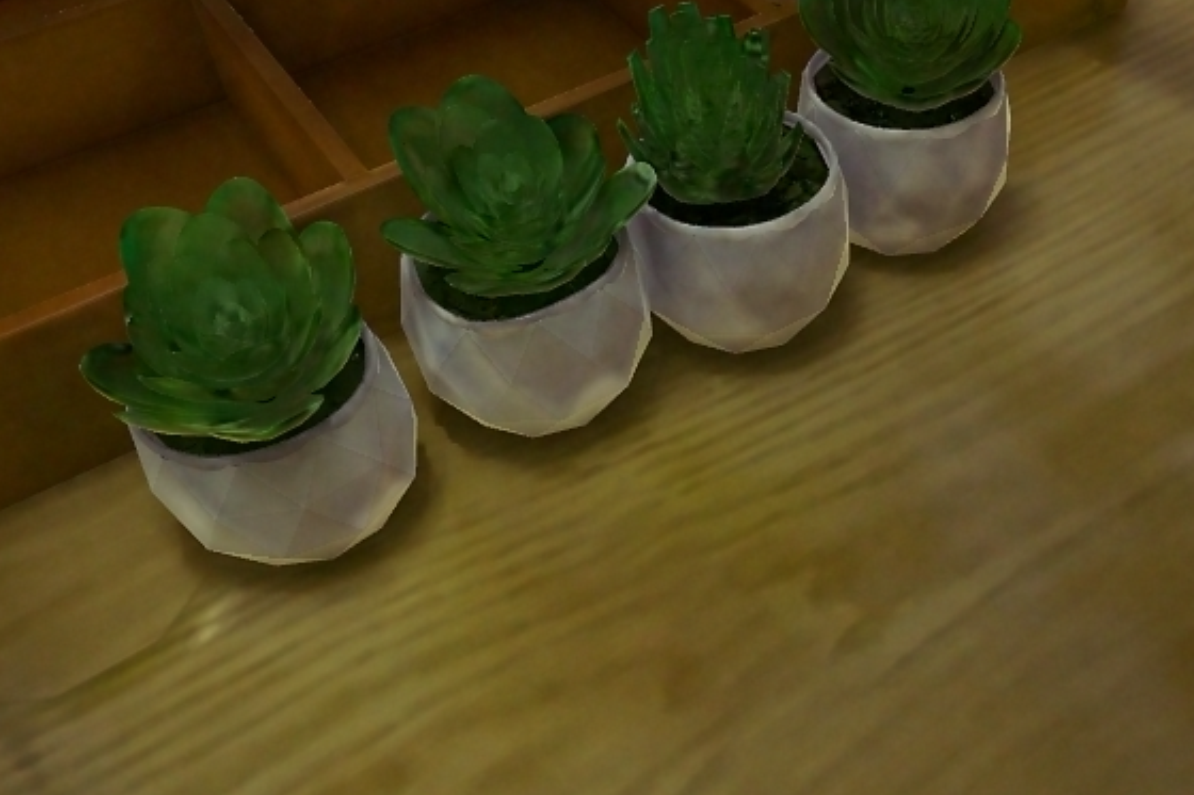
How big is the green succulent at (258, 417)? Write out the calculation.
True size ~ 8.6 cm
Edge pixels: (175, 208), (315, 560)
Apparent size = sqrt((315 - 175)**2 + (560 - 208)**2) = 379 px
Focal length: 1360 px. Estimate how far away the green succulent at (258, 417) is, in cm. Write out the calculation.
Depth = focal length * true size / apparent size = 1360 * 8.6 / 379 = 30.9 cm
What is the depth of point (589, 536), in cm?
33.8
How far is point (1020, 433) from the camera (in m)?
0.36
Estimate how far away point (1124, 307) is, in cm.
38.8
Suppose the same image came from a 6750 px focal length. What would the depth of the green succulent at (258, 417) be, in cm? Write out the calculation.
Depth = focal length * true size / apparent size = 6750 * 8.6 / 379 = 153.2 cm
